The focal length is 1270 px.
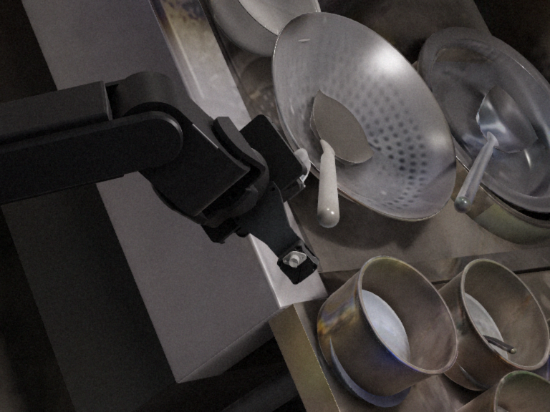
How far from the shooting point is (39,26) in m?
1.551

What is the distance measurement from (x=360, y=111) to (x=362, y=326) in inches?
16.49

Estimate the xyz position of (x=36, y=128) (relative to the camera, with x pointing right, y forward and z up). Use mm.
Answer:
(-175, 934, 57)

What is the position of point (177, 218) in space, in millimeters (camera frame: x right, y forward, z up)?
(-108, 1396, -14)

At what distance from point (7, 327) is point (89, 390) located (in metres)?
0.466

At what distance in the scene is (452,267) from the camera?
152.2 centimetres

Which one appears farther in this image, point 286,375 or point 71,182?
point 286,375

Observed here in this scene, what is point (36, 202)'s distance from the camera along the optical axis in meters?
1.674

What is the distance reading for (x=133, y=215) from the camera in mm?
1446

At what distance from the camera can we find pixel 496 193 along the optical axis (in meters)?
1.654

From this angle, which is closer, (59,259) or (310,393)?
(310,393)

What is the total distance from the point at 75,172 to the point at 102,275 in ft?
2.145

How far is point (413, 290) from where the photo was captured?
52.26 inches

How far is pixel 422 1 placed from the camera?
6.232 ft

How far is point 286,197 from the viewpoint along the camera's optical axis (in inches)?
42.81

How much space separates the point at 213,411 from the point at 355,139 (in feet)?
1.476

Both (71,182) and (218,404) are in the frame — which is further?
(218,404)
